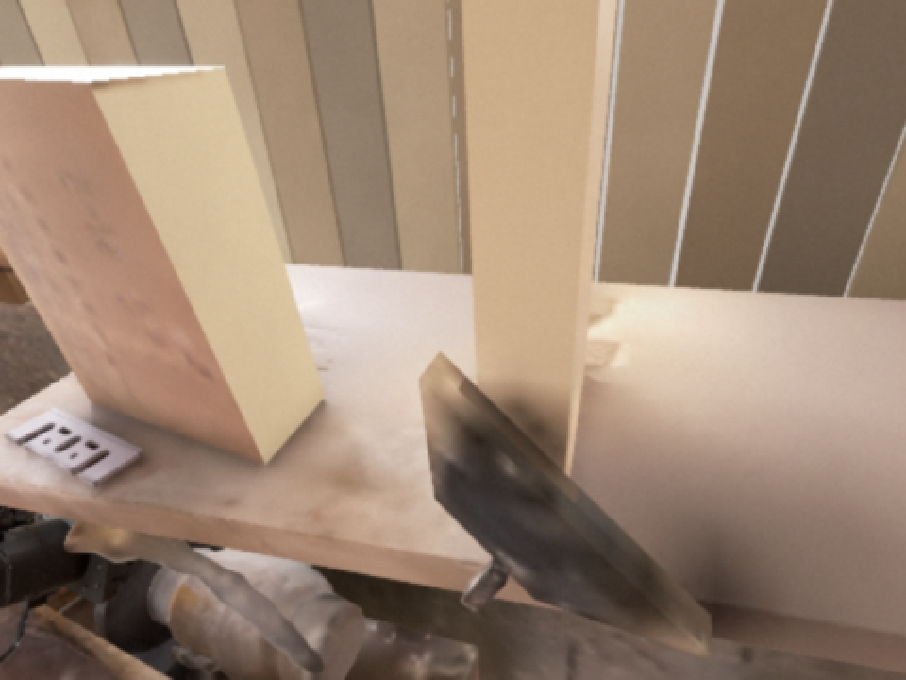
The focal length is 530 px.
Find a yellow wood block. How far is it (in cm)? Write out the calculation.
Position in the image: (184, 229)
Opposite edges: (59, 66), (281, 447)
Size in the image = sqrt((281 - 59)^2 + (447 - 66)^2) = 441 px
True size ≈ 20.4 cm
Depth = focal length * true size / size in the image = 530 * 20.4 / 441 = 24.5 cm
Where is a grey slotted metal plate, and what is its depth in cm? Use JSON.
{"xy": [125, 454], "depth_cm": 30.9}
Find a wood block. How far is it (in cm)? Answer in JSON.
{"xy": [553, 125], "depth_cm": 15.2}
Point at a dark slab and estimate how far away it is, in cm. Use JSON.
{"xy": [503, 471], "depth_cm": 19.9}
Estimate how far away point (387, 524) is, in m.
0.268
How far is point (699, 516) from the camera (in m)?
0.268
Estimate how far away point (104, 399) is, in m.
0.347
